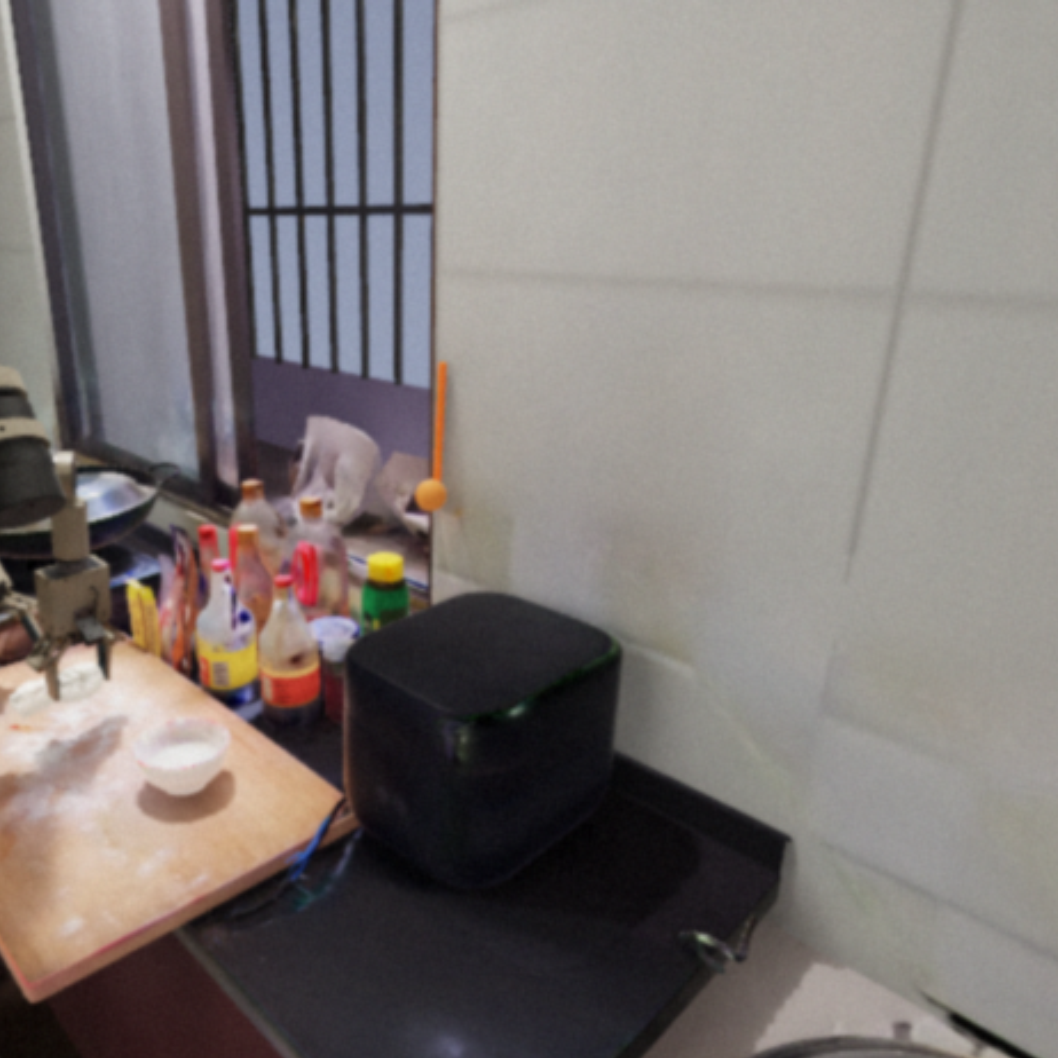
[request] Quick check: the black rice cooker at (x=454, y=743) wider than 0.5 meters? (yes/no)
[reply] No
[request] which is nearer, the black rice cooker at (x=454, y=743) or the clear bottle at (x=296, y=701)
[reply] black rice cooker
